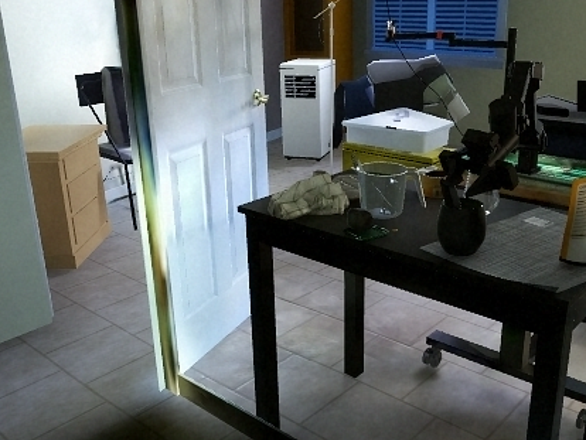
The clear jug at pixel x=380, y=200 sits 1.55 meters from the camera.
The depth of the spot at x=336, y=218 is 1.61 meters.
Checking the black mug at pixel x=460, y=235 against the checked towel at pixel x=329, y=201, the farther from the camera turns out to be the checked towel.
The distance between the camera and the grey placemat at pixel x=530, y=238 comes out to 1.43 meters.
